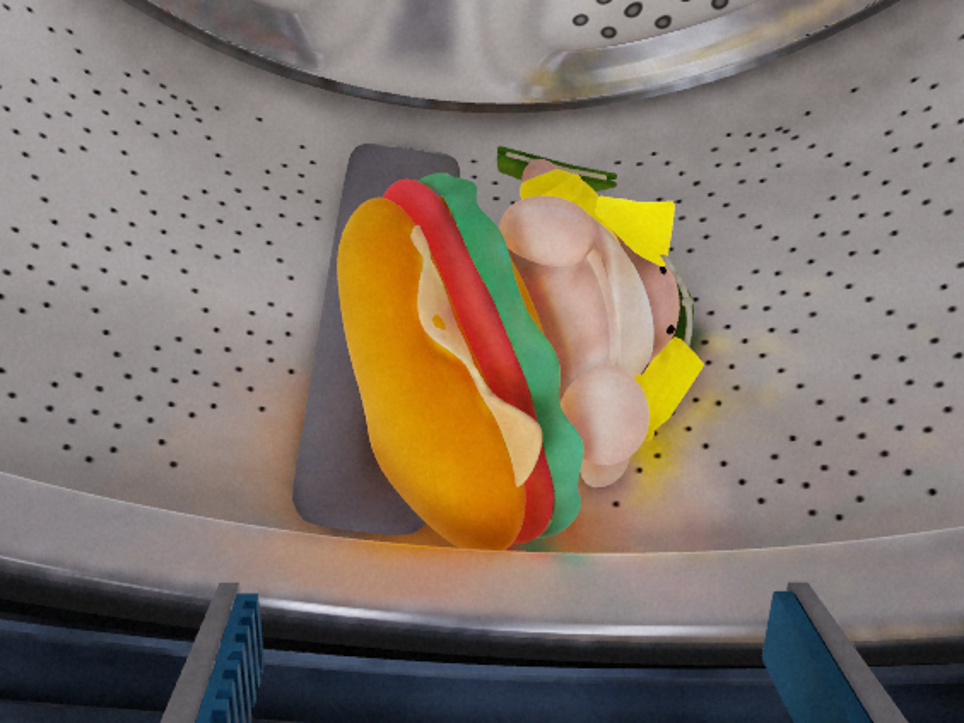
Input: Please report the left/right offset of the spot at pixel (x=575, y=693) from the gripper.
1. left by 26 mm
2. right by 26 mm
Output: 2.
Input: Sideways distance, fingertips to the spot at pixel (x=144, y=306)?
1. right by 139 mm
2. left by 139 mm
Output: 2.
Input: whats the distance gripper tips -> the spot at pixel (x=370, y=571)
1. 108 mm
2. 48 mm
3. 72 mm
Output: 1.
Input: Using the camera on my hand, how far up or down is the spot at pixel (x=575, y=693) from where I point?
1. down by 78 mm
2. up by 78 mm
Output: 1.
Input: distance from camera to the spot at pixel (x=144, y=306)?
1. 249 mm
2. 813 mm
3. 369 mm
4. 548 mm
Output: 3.
